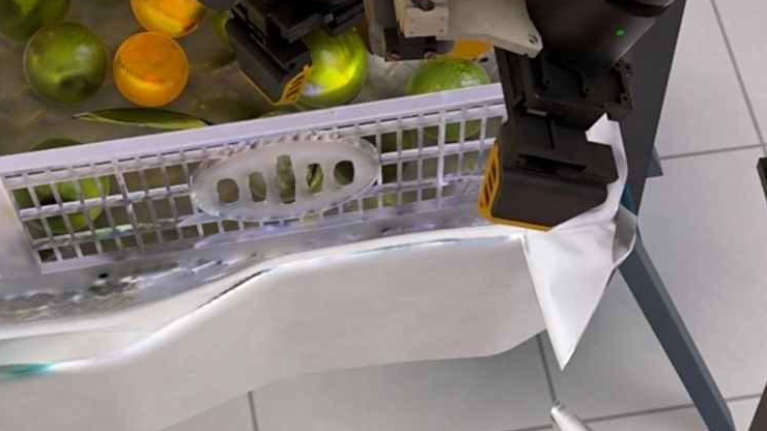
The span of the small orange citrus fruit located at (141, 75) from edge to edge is 0.05 meters.
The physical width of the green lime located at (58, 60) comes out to 0.06 meters.
